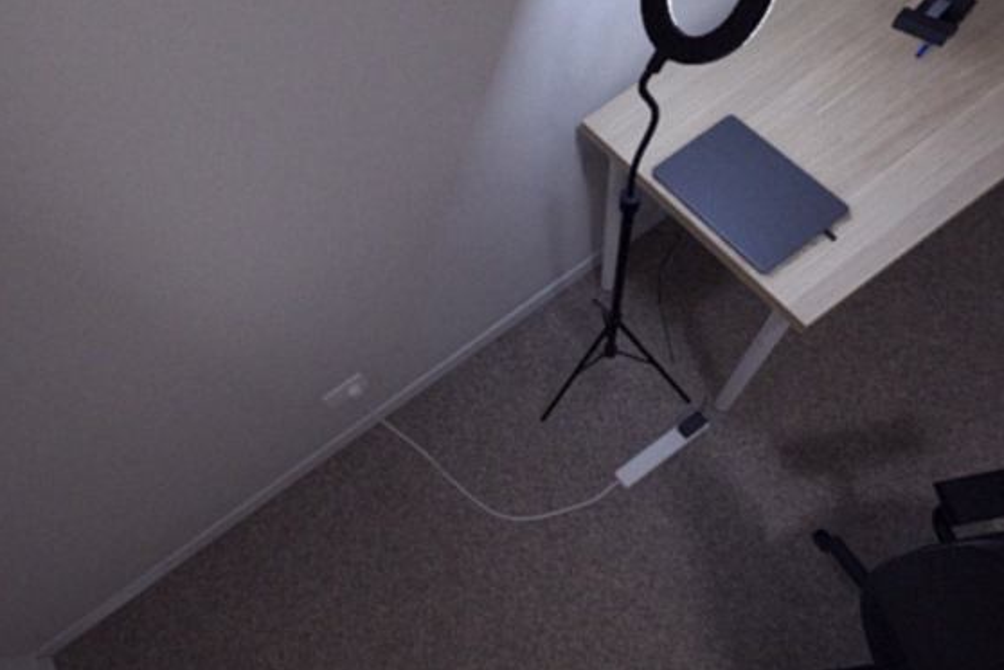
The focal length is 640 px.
Question: From the image, estimate how long the laptop located at column 735, row 197 really is. Report lengths in cm.
Answer: 30

